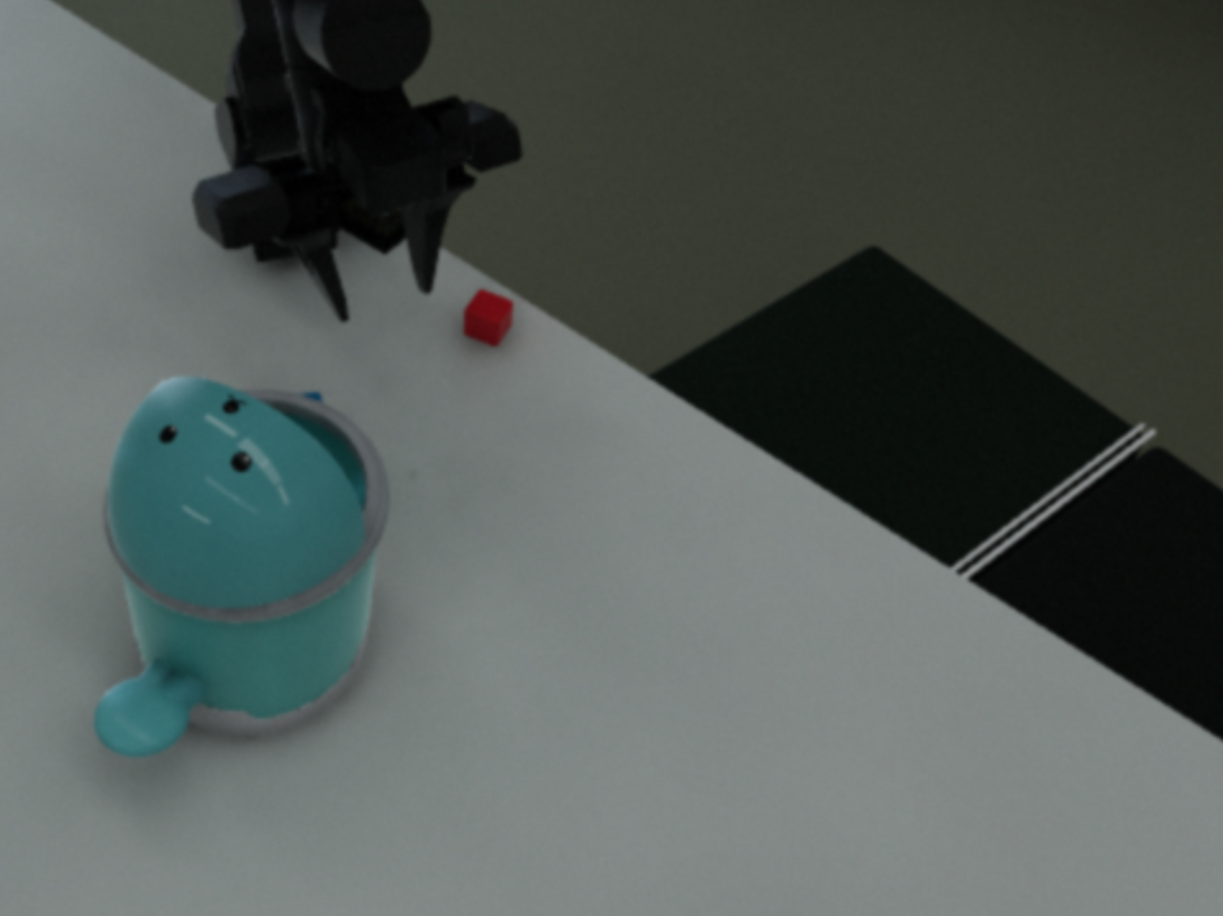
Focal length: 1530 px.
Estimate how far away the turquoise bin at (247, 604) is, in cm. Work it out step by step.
Real span ≈ 12.9 cm
Edges: (120, 565), (373, 574)
Span in the image = √((373 − 120)² + (574 − 565)²) = 253 px
Depth = focal length × real span / span in the image = 1530 × 12.9 / 253 = 78.0 cm
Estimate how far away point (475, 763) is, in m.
0.81
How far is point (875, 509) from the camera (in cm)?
133.7
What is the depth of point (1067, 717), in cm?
84.0
